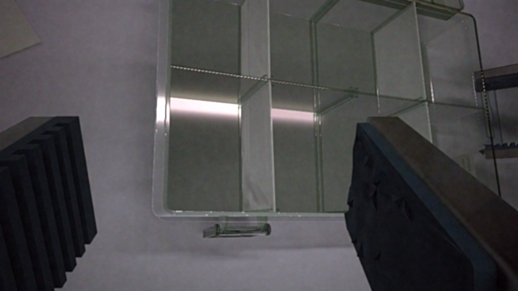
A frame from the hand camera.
> Along the gripper's pointing direction, would the point at (508, 158) lie beyond a 70 mm advance? (yes/no)
Yes
> Along the gripper's pointing direction, would the divider at (254, 170) lie beyond a 48 mm advance? (yes/no)
Yes
> Along the gripper's pointing direction, would the point at (513, 143) lie beyond a 70 mm advance? (yes/no)
Yes
> Estimate how far the divider at (254, 170) sits to the left or right of the gripper tips.
8 mm to the right
> By how much, and which way, is the point at (513, 143) off to the side of the gripper?
167 mm to the right
> how far sideways is the point at (508, 158) from the tool tip
165 mm to the right
